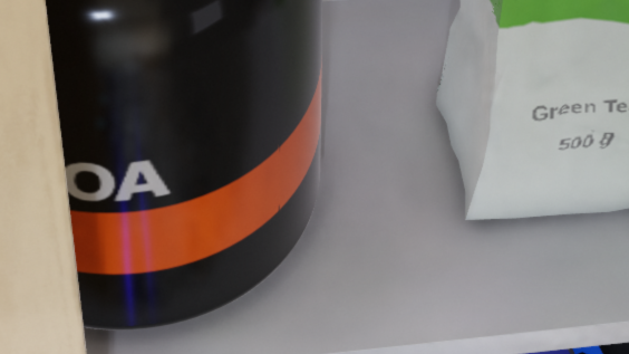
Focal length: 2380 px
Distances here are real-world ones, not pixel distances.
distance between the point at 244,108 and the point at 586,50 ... 17.1 cm
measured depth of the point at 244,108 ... 103.8 cm
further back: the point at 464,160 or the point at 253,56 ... the point at 464,160
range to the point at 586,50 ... 110.2 cm
